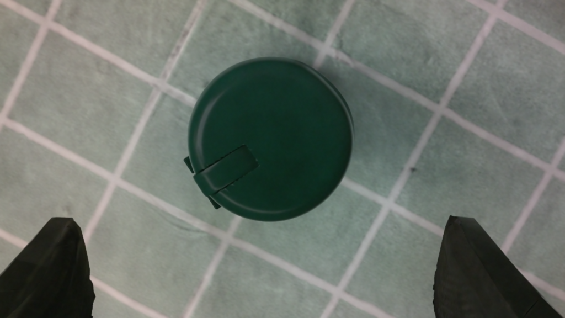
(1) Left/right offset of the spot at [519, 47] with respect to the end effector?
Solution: Around 3.5 inches to the right.
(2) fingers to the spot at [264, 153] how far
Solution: roughly 0.8 inches
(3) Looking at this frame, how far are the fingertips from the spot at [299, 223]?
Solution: Approximately 4.6 inches.
